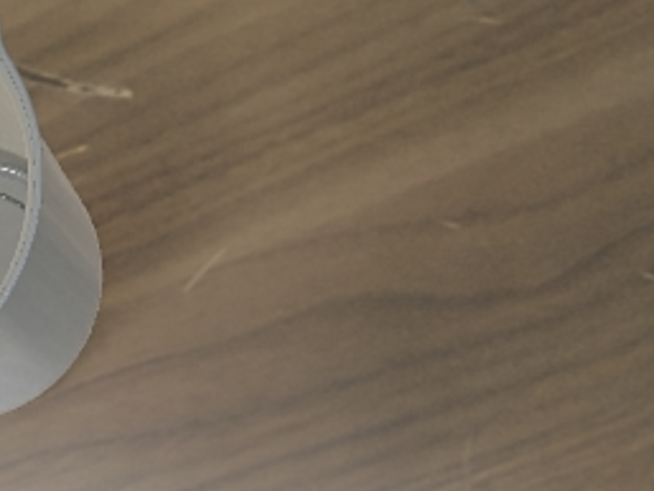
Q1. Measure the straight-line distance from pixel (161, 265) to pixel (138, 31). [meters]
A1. It's about 0.060 meters.

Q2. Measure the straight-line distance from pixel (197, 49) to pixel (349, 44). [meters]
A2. It's about 0.038 meters.

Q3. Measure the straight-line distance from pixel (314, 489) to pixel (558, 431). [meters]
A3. It's about 0.058 meters.

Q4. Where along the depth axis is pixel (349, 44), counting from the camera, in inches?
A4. Looks like 11.2 inches.

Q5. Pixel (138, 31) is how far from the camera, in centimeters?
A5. I'd estimate 28.4 centimeters.

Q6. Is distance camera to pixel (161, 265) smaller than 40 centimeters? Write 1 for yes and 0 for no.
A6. 1

